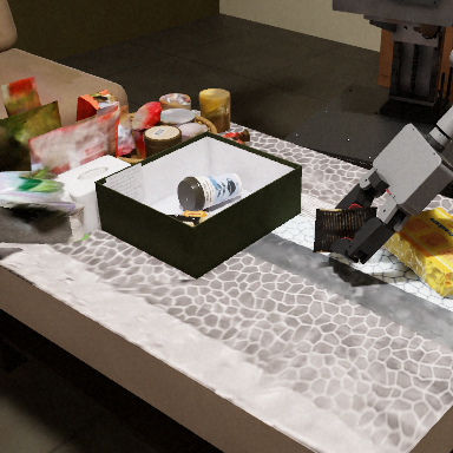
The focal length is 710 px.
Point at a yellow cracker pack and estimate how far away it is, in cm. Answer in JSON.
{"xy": [432, 254], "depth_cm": 137.9}
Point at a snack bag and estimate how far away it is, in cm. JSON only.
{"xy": [77, 152], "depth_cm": 156.4}
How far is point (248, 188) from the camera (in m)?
1.692
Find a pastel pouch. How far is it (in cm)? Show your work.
Position in the image: (58, 216)
Edge pixels: (44, 173), (44, 244)
Apparent size = 244 - 173 = 71 px
Physical size ≈ 15.2 cm
Depth = focal length · physical size / apparent size = 710 · 15.2 / 71 = 152.0 cm
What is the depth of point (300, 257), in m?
1.465
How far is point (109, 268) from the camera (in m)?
1.420
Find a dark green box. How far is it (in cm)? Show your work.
Position in the image: (241, 223)
Edge pixels: (122, 240), (295, 162)
Apparent size = √((295 - 122)² + (240 - 162)²) = 190 px
Physical size ≈ 40.7 cm
Depth = focal length · physical size / apparent size = 710 · 40.7 / 190 = 152.1 cm
